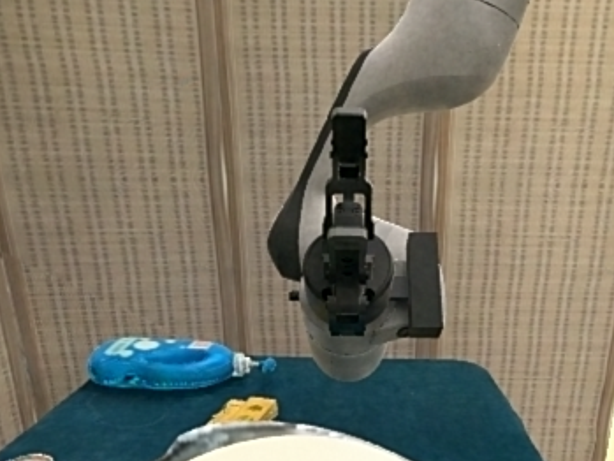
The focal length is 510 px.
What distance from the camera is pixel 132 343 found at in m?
0.849

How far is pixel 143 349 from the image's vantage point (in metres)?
0.823

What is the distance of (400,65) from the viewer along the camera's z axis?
1.684 feet

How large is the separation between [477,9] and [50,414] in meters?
0.747

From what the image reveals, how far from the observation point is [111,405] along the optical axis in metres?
0.763

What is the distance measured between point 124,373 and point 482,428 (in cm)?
55.0

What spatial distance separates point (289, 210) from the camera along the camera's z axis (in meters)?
0.559

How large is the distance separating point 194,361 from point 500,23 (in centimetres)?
62.8

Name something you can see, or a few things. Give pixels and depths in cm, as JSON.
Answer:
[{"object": "blue pump bottle", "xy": [180, 356], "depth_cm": 81.9}]

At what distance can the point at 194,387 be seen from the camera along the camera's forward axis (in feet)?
2.696

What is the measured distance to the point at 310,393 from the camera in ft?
2.601

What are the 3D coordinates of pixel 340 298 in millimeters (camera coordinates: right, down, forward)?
(21, 45, 314)

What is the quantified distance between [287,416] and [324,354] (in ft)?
0.885

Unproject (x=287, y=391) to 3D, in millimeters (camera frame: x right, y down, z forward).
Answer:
(-32, 269, 801)

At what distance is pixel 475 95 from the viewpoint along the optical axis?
0.526 metres
